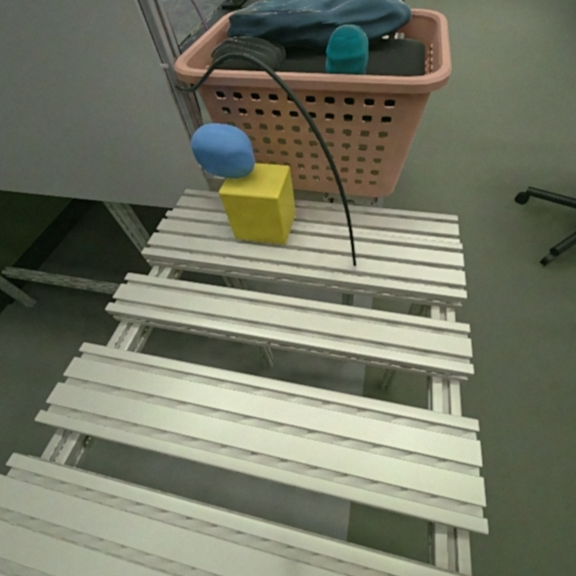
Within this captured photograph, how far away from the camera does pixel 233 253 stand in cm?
46.5

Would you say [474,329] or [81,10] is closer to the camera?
[81,10]

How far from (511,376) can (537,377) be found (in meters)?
0.081

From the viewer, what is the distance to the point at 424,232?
18.32 inches

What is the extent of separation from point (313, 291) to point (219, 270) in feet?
2.838

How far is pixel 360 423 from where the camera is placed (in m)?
0.324

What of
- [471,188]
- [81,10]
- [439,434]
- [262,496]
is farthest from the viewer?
[471,188]

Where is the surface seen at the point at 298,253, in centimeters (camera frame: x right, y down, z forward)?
(1.6, -5.0, 45.2)

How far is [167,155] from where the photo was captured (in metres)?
0.538

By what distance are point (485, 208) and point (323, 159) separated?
1356mm

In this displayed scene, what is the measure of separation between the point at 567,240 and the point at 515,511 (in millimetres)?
972

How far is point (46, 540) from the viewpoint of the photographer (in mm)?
307

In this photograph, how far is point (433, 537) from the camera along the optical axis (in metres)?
0.299

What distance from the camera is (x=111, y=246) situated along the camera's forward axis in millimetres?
1580

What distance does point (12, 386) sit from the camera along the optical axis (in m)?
1.241

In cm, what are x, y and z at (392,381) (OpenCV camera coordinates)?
(32.5, 28.5, 99.7)

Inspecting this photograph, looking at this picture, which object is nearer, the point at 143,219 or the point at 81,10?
the point at 81,10

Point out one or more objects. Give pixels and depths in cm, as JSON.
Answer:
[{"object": "yellow block", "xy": [266, 186], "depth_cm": 40.2}]
